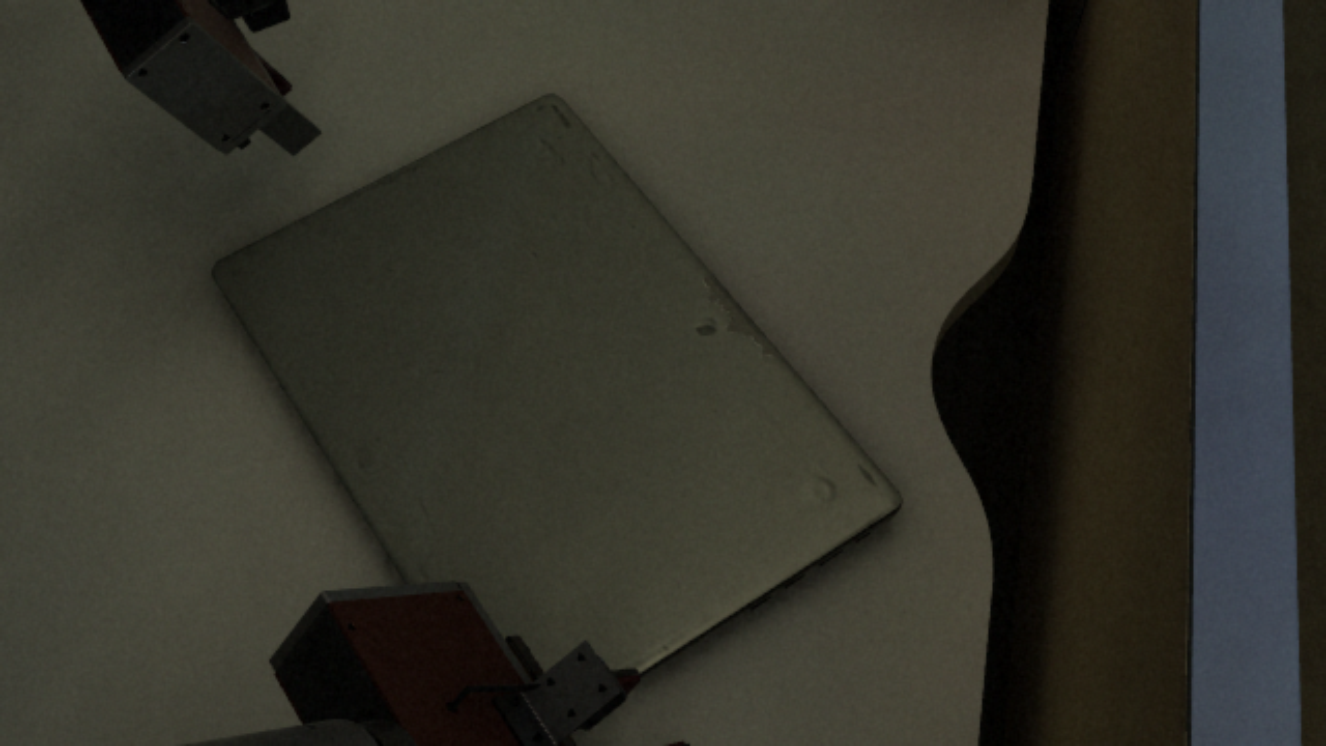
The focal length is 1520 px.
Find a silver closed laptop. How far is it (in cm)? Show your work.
Location: (487, 436)
Edge pixels: (362, 513), (722, 284)
Size in the image = √((722 − 362)² + (513 − 284)²) = 427 px
True size ≈ 24.7 cm
Depth = focal length × true size ÷ size in the image = 1520 × 24.7 ÷ 427 = 87.9 cm
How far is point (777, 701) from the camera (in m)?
0.78
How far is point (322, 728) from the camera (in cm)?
54.2
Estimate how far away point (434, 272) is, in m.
0.91
